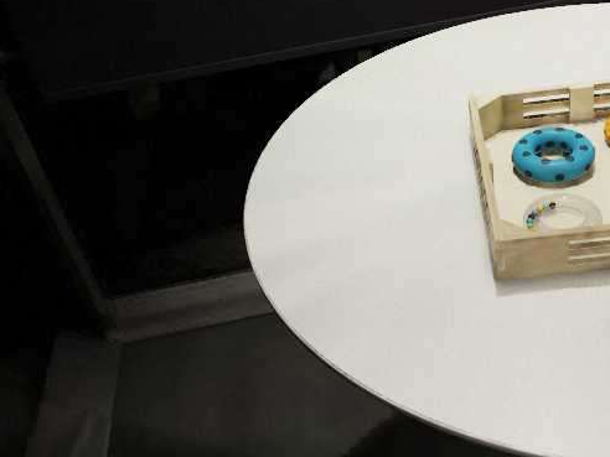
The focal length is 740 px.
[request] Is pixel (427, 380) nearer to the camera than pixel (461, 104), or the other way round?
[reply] Pixel (461, 104) and pixel (427, 380) differ in depth, and the closer of them is pixel (427, 380).
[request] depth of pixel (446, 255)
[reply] The camera sees pixel (446, 255) at a depth of 778 mm.
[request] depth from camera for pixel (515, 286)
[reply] The range from the camera to pixel (515, 286) is 720 mm.
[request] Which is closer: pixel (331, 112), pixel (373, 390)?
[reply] Of pixel (331, 112) and pixel (373, 390), the lower depth value goes to pixel (373, 390).
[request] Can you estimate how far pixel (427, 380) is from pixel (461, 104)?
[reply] Straight-line distance, pixel (461, 104) to pixel (427, 380): 498 mm.
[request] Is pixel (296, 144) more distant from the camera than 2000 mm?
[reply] no
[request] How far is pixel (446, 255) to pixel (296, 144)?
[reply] The estimated distance from pixel (296, 144) to pixel (446, 255) is 329 mm.
